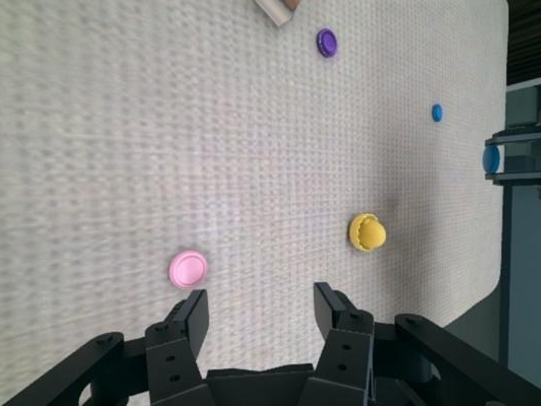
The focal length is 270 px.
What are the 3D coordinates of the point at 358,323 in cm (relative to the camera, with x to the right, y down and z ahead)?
(3.2, 4.4, 9.9)

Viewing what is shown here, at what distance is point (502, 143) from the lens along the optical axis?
26.4 centimetres

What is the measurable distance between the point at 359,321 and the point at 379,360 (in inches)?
0.57

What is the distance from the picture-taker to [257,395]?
0.222 ft

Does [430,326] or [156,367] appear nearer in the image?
[156,367]

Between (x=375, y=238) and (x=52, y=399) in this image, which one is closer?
(x=52, y=399)

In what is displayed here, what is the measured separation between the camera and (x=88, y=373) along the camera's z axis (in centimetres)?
7.9

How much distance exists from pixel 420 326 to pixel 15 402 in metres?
0.121

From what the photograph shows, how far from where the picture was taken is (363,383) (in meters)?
0.062

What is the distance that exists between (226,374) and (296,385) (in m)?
0.021

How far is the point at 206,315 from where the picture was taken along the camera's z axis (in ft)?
0.465

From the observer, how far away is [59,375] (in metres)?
0.077

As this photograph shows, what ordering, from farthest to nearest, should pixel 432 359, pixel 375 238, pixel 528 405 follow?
pixel 375 238
pixel 432 359
pixel 528 405

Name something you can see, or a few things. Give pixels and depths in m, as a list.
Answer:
- yellow container (354, 241): 0.333 m

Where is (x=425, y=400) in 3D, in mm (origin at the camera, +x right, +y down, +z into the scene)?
(49, 63, 87)

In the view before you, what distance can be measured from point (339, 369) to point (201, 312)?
0.268 ft

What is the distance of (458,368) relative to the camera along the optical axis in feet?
0.239

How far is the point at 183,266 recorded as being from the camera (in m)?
0.211
